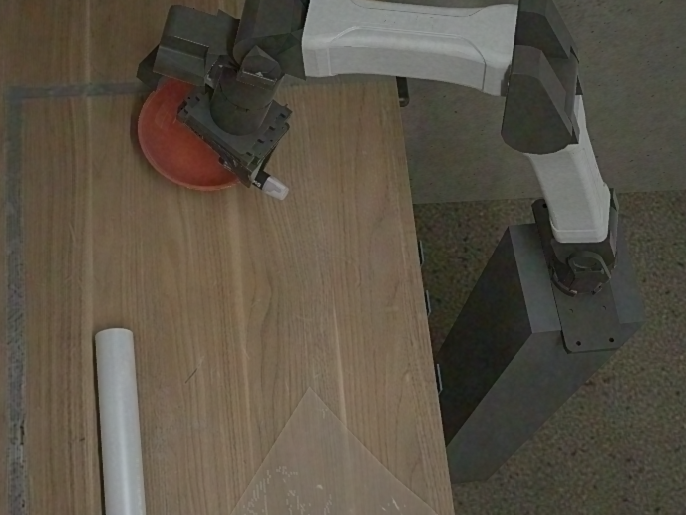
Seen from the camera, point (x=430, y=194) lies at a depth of 228 cm.
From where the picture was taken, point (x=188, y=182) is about 131 cm away.
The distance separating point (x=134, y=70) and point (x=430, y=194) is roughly 100 cm.
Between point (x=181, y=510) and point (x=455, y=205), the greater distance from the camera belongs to point (x=455, y=205).
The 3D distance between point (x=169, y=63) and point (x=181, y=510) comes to 47 cm.
